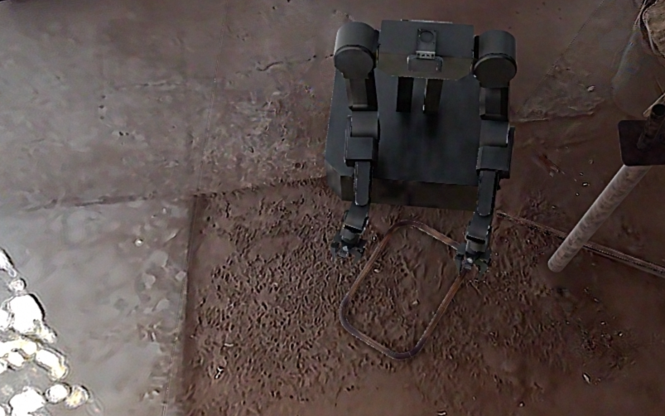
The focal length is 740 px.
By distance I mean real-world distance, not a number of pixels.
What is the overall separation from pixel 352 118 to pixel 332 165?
18.9 cm

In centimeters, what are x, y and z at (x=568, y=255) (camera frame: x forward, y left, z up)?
(243.3, -77.5, -15.6)

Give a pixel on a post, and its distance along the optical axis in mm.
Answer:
(635,137), 1747 mm

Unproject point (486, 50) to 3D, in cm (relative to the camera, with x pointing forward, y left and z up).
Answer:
(206.8, -42.8, 43.8)

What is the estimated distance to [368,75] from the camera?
216.5 centimetres

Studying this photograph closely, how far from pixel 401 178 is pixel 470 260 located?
384 mm

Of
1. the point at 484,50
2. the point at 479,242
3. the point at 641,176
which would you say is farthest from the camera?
the point at 479,242

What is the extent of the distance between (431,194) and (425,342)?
0.508m

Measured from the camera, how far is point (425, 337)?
8.206 ft

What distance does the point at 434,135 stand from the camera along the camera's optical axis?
2548 millimetres

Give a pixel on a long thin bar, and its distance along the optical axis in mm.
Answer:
(638,260), 2582 mm

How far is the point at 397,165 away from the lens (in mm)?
2509

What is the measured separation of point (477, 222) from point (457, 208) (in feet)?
1.089

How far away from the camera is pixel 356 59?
211.1cm

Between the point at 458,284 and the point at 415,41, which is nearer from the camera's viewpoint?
the point at 415,41

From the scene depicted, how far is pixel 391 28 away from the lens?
2105 millimetres

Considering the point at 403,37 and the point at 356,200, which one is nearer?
the point at 403,37

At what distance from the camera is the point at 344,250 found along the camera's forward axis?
2.328 meters

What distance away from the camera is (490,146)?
2388 mm
